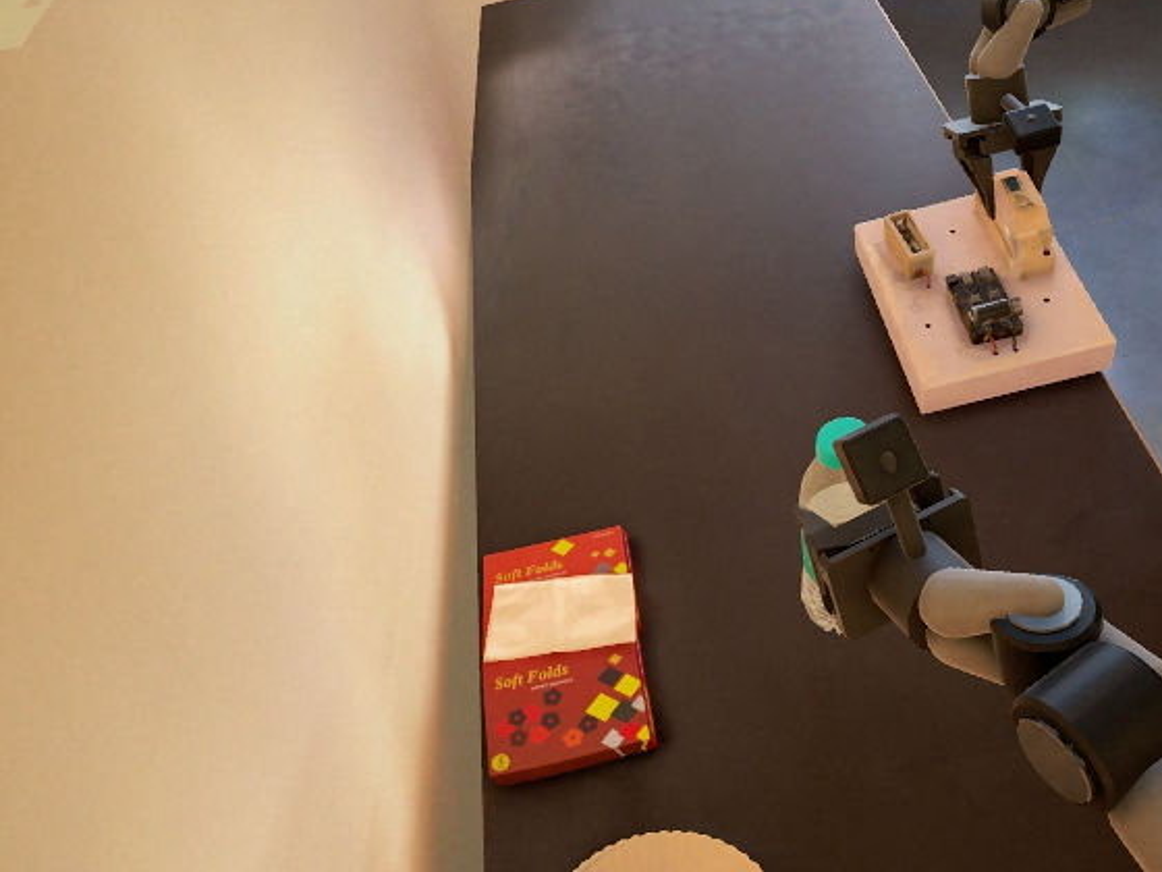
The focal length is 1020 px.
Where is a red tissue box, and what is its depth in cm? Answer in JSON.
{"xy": [555, 736], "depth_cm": 83.1}
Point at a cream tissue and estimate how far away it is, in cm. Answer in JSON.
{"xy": [521, 636], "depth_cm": 89.1}
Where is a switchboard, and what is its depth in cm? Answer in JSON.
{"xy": [994, 337], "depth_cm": 99.2}
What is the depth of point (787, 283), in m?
1.17
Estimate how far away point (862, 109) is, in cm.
136.3
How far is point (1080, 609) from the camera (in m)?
0.53
